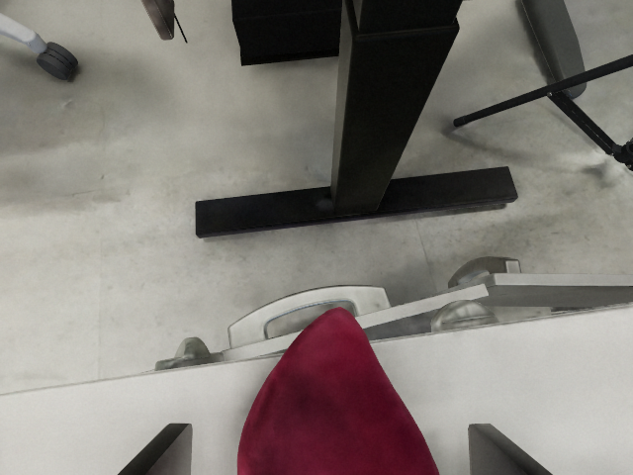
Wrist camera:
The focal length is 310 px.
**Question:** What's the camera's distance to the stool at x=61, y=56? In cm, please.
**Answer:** 68.1

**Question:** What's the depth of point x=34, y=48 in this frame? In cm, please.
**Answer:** 65.3

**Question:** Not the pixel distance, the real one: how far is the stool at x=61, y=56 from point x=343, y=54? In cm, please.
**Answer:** 73.7

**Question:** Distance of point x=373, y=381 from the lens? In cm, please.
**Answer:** 8.6

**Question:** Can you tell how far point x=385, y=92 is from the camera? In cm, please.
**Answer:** 28.7

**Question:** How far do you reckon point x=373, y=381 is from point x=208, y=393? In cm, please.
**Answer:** 7.0

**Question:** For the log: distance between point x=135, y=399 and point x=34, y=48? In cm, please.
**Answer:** 86.9

